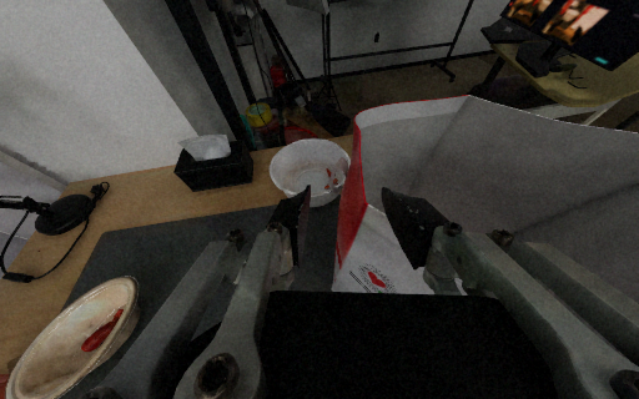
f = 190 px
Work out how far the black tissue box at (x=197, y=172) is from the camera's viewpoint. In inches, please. Approximately 22.8 in
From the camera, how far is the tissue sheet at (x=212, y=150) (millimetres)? Approximately 586 mm
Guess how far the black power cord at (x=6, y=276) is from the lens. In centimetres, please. Approximately 49.1 cm
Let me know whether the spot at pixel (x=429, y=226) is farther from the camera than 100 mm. No
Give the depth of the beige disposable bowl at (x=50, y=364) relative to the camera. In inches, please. Approximately 14.7 in
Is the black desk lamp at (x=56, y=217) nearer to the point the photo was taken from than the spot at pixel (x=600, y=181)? No
